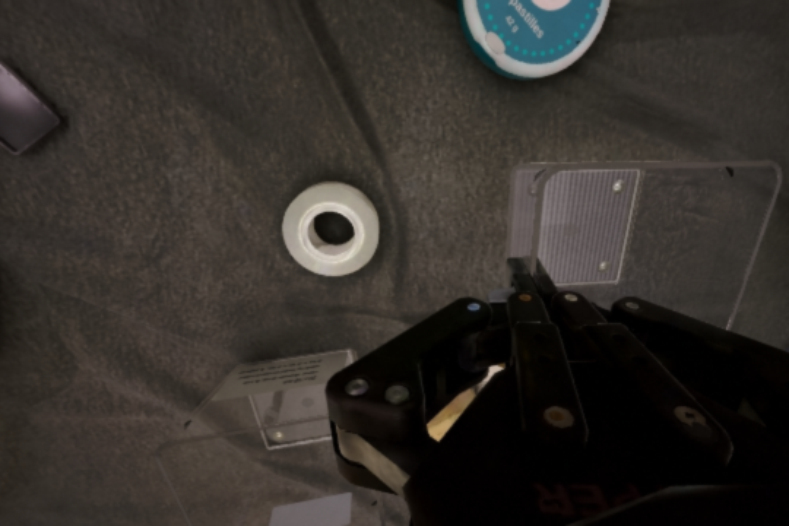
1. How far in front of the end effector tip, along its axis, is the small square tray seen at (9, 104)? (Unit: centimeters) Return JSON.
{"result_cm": 4.0}
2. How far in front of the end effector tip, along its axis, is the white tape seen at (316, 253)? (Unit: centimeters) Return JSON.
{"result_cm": 4.5}
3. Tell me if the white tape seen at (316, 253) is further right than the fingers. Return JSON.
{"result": false}
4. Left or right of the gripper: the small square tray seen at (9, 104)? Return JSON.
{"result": "left"}
